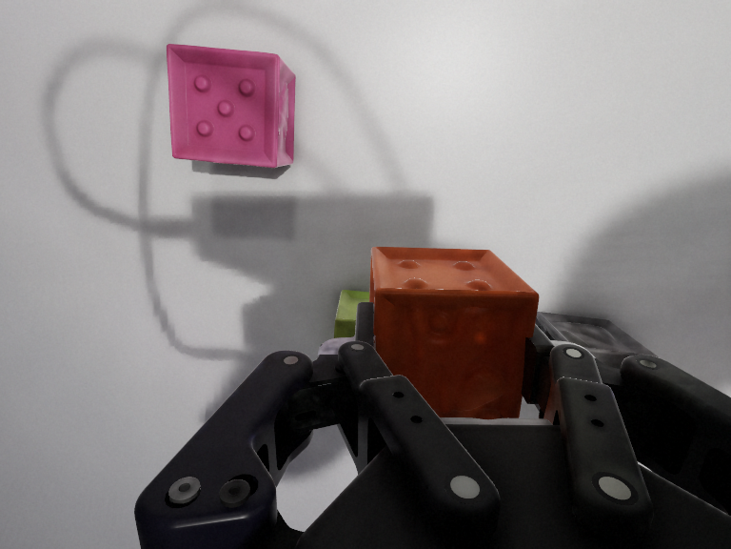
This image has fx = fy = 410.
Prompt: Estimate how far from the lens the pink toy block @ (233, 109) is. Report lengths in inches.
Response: 8 in

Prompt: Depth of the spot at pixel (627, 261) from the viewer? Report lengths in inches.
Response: 11 in

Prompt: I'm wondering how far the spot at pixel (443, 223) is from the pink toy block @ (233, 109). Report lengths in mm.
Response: 144 mm

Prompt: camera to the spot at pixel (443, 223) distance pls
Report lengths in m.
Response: 0.28 m

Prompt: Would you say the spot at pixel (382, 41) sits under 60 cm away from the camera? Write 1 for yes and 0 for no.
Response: 1

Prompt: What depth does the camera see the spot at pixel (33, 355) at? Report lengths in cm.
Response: 31 cm

